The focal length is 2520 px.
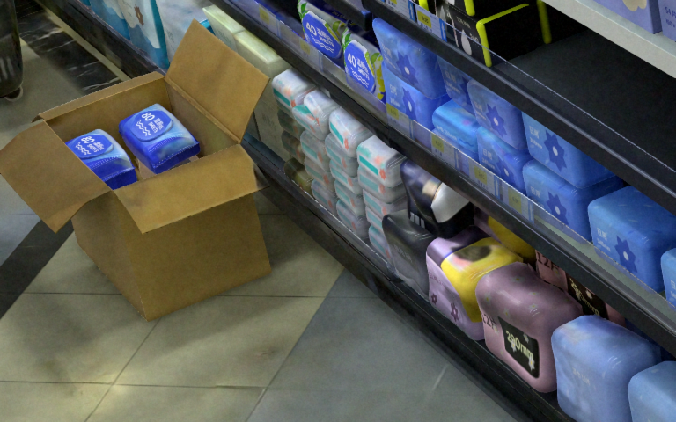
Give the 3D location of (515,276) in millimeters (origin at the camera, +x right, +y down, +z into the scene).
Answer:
(278, 103, 3941)

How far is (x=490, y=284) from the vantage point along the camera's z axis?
393.1cm

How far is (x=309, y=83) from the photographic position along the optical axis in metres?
4.565

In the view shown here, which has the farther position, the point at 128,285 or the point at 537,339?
the point at 128,285

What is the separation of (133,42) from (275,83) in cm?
86.4

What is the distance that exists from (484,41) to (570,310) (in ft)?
1.468

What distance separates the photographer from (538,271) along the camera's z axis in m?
4.011

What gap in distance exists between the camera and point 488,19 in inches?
145.24

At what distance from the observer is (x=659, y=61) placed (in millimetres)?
3159

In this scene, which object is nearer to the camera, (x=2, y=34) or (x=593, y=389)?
(x=593, y=389)

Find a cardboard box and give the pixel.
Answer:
(157, 247)

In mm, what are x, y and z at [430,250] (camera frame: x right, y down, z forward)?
(152, 64, 4114)

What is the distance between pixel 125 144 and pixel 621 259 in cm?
158.0

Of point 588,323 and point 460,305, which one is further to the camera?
point 460,305

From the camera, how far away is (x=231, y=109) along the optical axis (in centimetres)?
461.4

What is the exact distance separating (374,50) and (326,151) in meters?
0.277

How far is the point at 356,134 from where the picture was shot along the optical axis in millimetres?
4343

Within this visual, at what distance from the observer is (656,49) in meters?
3.157
